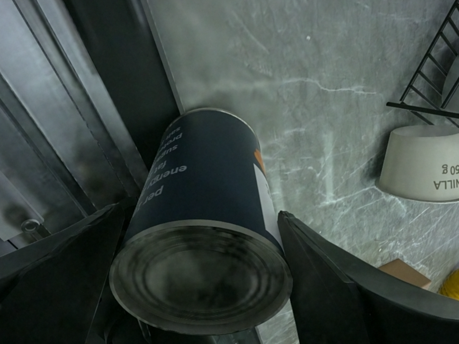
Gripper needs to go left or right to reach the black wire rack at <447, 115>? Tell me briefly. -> Hmm, right.
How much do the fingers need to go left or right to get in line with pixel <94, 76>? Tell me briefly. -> Looks like 5.7 cm to the left.
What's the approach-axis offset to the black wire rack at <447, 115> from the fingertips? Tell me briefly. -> Roughly 12.5 cm ahead of the tips.
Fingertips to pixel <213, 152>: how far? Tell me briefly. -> About 2.7 cm.
